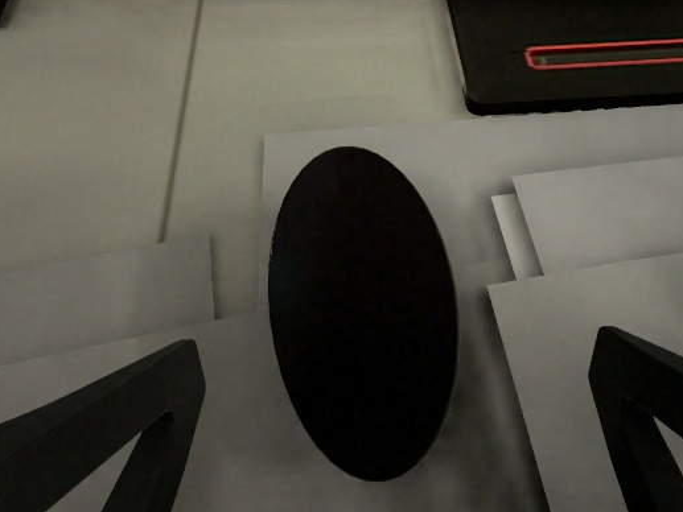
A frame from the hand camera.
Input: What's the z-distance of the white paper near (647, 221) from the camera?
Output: about 0.178 meters
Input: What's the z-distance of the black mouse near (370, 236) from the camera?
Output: about 0.157 meters
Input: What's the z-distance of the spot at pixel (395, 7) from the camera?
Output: about 0.276 meters
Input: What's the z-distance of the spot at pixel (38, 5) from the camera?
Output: about 0.298 meters
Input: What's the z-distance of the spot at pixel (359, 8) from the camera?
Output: about 0.278 meters
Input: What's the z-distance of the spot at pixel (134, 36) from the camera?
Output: about 0.279 meters
